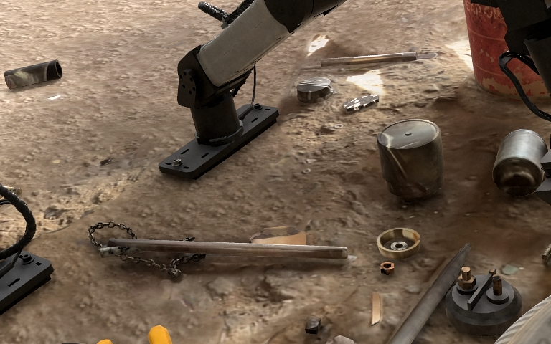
[request] Does the camera see the dark grey round cap at (491, 309) from a shorter distance than pixel (527, 328)?
[reply] nope
[request] How far from the dark metal chain at (175, 271) is the long metal bar at (447, 278)? [millimetres] Reply in plain English.
[reply] I get 288 mm.
[request] How much further from the camera does the dark metal chain at (175, 271) appear to be than the long metal bar at (447, 278)? [millimetres] Reply in plain English.
[reply] Just about 111 mm.
[request] Can you tell if the dark hollow sleeve at (36, 70) is closer to the camera than the cream-yellow ring at (392, 233)?
[reply] nope
[request] camera to the metal rod at (193, 247) distance pls
[millimetres] Reply in plain English.
[reply] Looks like 790 mm.
[request] Any idea how far the metal rod at (193, 247) is from the dark hollow sleeve at (36, 70)? [millimetres] Reply in plain English.
[reply] They're about 843 mm apart.
[request] Please compare pixel (407, 336) and pixel (242, 15) and say which is nearer to the camera. Reply in plain English.
[reply] Closer: pixel (407, 336)
[request] distance camera the dark grey metal cylinder at (413, 176)
[millimetres] Reply in plain English.
[reply] Roughly 797 mm.
